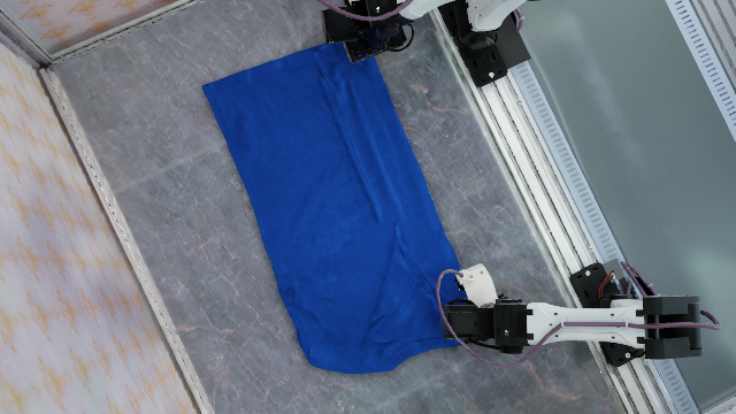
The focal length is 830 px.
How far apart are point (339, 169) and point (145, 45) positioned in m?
0.438

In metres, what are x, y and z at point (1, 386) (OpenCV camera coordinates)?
(-0.308, 0.151, 0.702)

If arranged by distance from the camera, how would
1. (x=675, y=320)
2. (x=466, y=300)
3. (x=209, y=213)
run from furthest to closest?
(x=209, y=213) > (x=466, y=300) > (x=675, y=320)

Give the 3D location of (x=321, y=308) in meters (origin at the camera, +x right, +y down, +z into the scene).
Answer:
(-0.088, 0.192, 1.573)

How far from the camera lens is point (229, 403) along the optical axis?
155.0 cm

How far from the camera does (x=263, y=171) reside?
158.6 centimetres

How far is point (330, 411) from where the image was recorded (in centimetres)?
156.9

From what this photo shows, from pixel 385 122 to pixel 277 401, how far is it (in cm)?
56.9

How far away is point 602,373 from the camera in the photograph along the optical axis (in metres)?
1.651

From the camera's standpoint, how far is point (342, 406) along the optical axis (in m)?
1.572

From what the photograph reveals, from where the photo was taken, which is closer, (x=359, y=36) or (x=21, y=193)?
(x=21, y=193)

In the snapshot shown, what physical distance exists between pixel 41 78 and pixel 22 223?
2.262ft

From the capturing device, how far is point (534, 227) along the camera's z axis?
166.0cm

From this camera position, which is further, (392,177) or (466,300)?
(392,177)

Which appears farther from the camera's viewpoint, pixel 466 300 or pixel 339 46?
pixel 339 46

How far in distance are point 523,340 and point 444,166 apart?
44.9 cm

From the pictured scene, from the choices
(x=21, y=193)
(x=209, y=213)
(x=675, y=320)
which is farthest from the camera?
(x=209, y=213)

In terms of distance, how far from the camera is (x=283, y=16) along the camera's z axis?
1.620 meters

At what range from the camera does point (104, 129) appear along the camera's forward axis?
61.63 inches

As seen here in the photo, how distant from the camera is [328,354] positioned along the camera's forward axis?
1571 mm

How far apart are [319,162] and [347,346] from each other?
13.93 inches

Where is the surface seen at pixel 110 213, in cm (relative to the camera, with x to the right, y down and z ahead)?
(-48.0, 1.2, 156.1)

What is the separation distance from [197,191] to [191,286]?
7.06 inches
